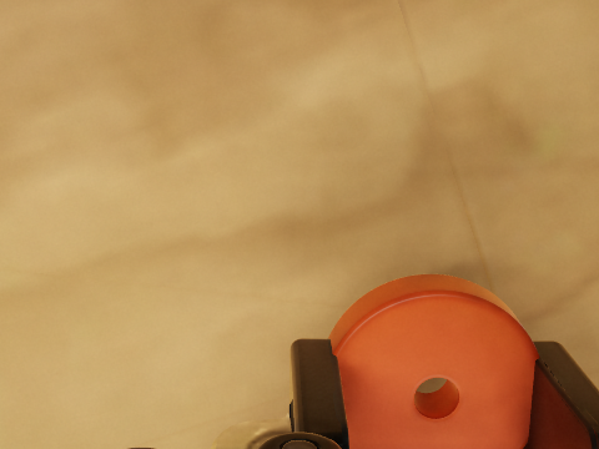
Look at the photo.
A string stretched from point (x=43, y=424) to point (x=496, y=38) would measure 4.7in.
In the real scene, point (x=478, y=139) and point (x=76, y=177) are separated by 3.1in, point to point.
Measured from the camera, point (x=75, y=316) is 7.6in away.
